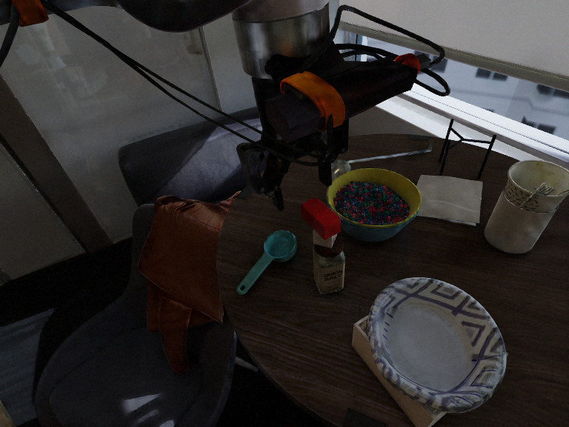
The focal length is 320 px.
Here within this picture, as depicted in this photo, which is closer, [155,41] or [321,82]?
[321,82]

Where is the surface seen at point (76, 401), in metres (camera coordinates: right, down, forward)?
(-0.696, 0.629, 1.055)

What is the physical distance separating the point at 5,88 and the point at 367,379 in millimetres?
1888

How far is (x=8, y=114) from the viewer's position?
1494 mm

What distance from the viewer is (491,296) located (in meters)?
0.509

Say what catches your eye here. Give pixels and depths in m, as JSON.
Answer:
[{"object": "red block", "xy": [317, 213], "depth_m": 0.447}, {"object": "yellow bowl", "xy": [384, 178], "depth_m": 0.663}, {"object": "patterned bowl", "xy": [444, 345], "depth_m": 0.398}, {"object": "napkins", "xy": [461, 204], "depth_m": 0.652}, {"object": "white mug", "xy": [520, 232], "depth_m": 0.526}, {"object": "silver utensil", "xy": [344, 167], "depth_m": 0.727}]

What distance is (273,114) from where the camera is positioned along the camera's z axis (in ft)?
0.824

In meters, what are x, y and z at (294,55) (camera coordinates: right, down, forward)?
(0.009, -0.136, 0.272)

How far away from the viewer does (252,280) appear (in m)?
0.558

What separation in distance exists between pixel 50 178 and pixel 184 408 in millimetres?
1448

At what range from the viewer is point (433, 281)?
1.351 ft

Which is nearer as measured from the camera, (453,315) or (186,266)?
(453,315)

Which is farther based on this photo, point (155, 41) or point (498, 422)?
point (155, 41)

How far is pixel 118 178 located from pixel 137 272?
894 mm

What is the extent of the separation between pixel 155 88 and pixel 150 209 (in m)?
0.908

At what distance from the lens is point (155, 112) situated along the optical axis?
1.800 meters

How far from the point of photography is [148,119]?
1.804 metres

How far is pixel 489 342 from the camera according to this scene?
36.7cm
